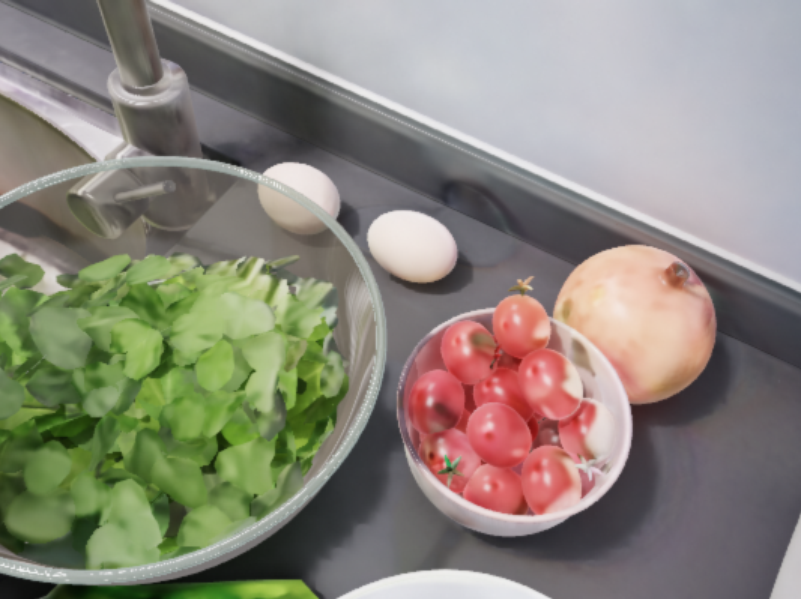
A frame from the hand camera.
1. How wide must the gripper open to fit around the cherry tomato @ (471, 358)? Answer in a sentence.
A gripper closing on the cherry tomato @ (471, 358) needs an opening of about 3 centimeters.
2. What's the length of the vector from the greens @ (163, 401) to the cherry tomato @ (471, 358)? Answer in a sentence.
distance from the greens @ (163, 401) to the cherry tomato @ (471, 358) is roughly 14 centimeters
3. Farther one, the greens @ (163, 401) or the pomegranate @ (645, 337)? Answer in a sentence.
Out of the greens @ (163, 401) and the pomegranate @ (645, 337), the one further from the camera is the pomegranate.
